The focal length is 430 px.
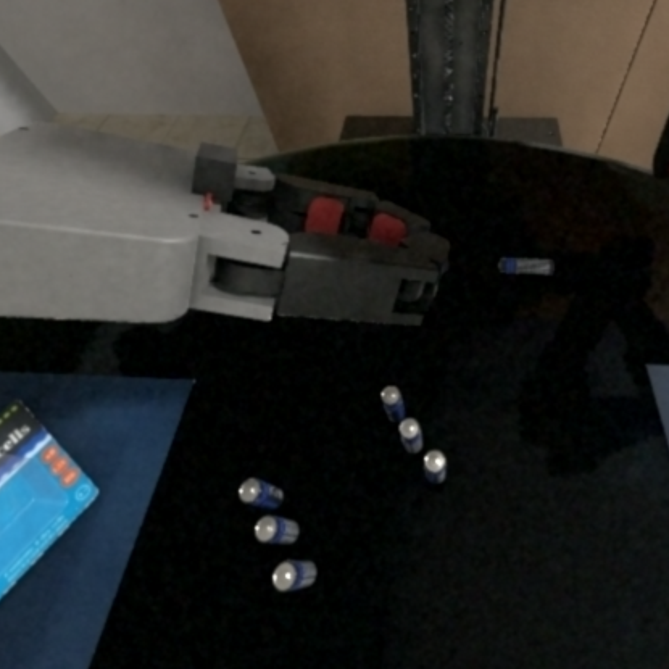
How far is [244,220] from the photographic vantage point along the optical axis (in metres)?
0.248

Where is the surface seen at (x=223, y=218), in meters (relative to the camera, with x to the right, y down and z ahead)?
(-0.057, -0.069, 0.243)

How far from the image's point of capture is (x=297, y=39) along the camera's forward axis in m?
0.888

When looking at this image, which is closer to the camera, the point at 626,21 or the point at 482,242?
the point at 482,242

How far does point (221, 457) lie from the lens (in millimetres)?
373

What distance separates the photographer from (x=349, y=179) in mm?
465

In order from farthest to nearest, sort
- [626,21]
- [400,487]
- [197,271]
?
1. [626,21]
2. [400,487]
3. [197,271]

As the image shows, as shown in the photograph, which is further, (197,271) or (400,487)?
(400,487)

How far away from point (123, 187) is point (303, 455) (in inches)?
8.72

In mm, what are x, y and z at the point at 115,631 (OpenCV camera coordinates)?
(-123, 169, 346)

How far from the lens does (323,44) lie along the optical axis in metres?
0.883

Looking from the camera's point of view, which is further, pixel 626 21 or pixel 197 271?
pixel 626 21

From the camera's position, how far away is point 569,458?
30.9 cm

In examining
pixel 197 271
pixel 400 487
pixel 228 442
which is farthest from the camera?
pixel 228 442

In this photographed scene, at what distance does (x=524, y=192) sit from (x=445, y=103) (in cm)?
41.3

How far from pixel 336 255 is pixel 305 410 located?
6.66 inches

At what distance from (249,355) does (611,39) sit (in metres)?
0.967

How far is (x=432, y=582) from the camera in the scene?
0.307 meters

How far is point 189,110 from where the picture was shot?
1723mm

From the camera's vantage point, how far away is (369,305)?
255mm

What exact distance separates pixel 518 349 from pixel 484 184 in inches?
7.56

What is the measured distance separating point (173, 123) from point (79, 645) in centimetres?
181.6

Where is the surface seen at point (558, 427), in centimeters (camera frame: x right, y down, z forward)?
(17.3, 6.6, 31.8)
